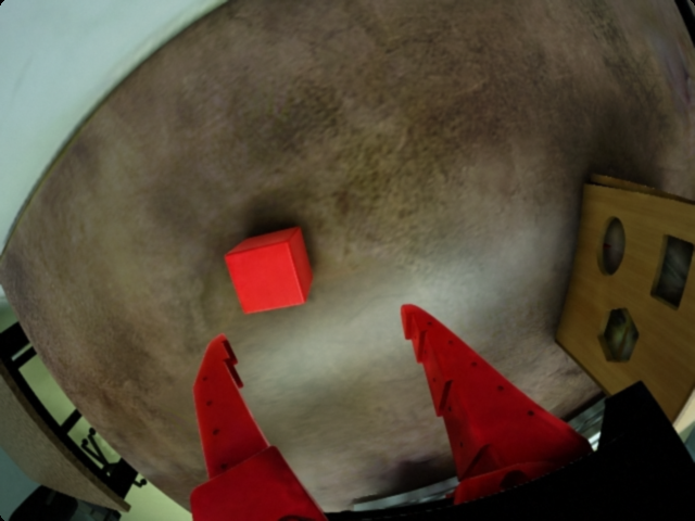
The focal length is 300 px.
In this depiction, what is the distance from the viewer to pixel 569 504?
1.9 centimetres

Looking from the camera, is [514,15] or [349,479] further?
[349,479]

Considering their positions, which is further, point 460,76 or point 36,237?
point 36,237

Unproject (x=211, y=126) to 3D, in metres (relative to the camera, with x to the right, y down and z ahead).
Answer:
(-0.087, -0.086, 0.164)

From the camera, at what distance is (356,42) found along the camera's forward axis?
14.8 centimetres

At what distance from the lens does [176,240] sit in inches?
7.34

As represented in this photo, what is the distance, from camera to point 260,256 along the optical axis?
0.149 metres

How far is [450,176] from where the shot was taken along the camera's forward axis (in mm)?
174

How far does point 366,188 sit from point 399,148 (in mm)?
32

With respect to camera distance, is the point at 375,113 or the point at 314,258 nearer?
the point at 375,113

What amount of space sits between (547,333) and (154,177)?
1.090 ft

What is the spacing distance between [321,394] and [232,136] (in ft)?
0.666

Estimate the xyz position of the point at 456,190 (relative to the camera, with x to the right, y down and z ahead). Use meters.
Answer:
(0.069, -0.044, 0.176)

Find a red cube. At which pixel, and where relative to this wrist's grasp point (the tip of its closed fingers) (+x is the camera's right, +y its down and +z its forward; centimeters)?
[265, 286], offset (-4.5, -0.5, 5.1)

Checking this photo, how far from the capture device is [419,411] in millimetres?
232

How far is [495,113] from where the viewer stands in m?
0.160

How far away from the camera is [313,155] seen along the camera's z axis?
0.560 ft

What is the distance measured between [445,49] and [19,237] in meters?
0.444
